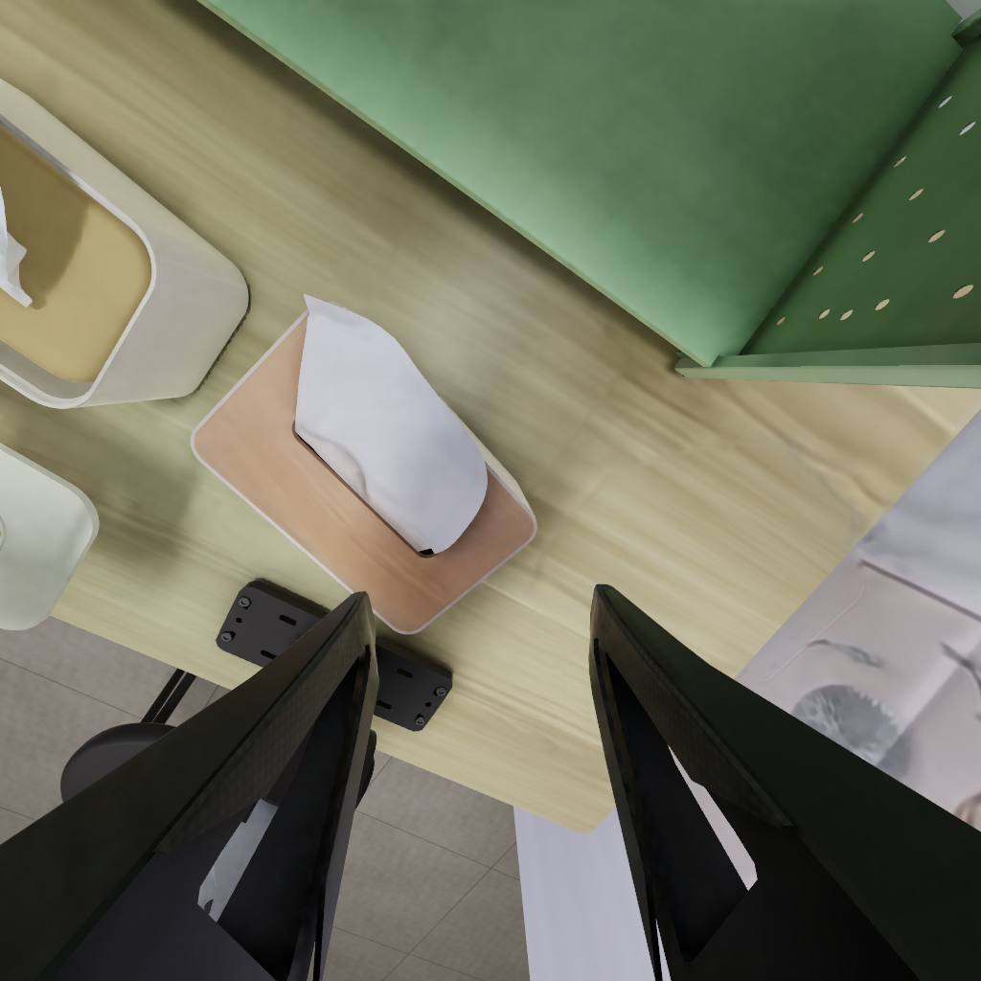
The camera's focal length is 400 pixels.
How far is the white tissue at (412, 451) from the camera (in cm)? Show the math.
Actual span: about 12.2 cm
Edge pixels: (303, 346), (476, 513)
Span in pixels = sqrt((476 - 303)^2 + (513 - 346)^2) = 240 px
Depth = focal length * actual span / span in pixels = 400 * 12.2 / 240 = 20.3 cm
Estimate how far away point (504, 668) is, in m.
0.385
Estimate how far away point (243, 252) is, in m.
0.277
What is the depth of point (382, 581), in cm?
25.8
